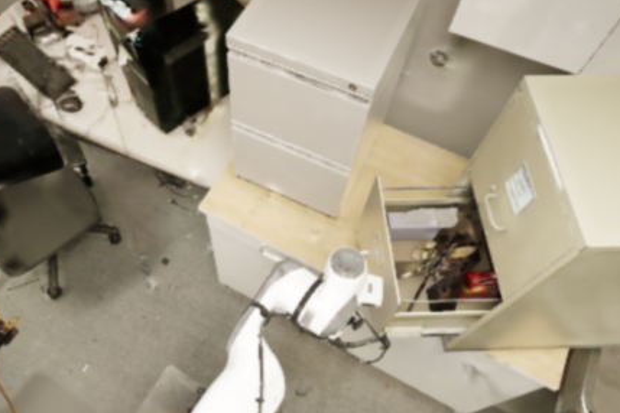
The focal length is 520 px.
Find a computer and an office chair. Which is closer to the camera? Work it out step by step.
Computer: at (178, 54), depth ≈ 186.6 cm
Office chair: at (46, 212), depth ≈ 225.2 cm
Comparison: 186.6 < 225.2
Closer to the camera: computer
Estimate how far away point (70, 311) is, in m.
2.509
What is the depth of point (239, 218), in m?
1.760
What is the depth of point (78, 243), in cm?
268.4
